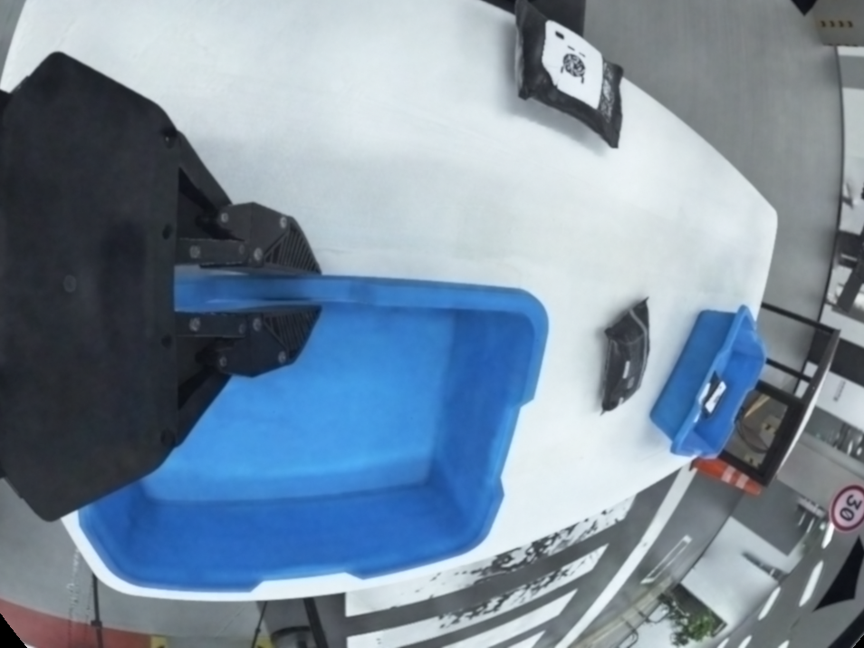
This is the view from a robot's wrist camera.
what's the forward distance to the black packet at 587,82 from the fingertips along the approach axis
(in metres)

Looks like 0.066 meters.

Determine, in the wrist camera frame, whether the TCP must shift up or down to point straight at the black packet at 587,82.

Up, in its own frame.

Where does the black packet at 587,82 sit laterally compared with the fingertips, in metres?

Just about 0.185 meters to the right.

